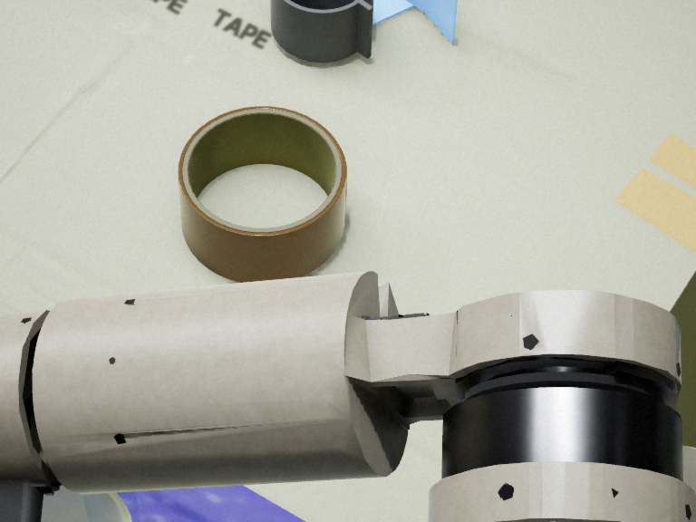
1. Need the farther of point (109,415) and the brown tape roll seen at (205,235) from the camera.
the brown tape roll seen at (205,235)
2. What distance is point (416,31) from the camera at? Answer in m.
1.46 m
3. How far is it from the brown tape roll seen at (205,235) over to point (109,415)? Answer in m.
0.57 m
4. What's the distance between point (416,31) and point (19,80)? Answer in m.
0.26 m
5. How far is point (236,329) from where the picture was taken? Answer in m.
0.74 m
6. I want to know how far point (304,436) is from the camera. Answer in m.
0.74 m
